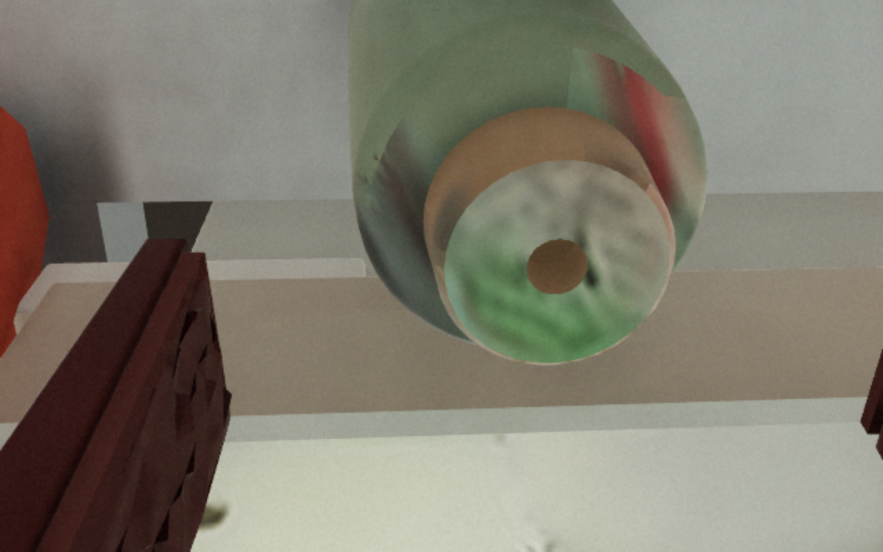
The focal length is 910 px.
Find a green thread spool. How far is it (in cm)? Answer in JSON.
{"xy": [571, 137], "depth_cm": 10.4}
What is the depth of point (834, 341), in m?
0.174
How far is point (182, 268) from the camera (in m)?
0.084
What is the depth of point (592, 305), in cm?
10.9
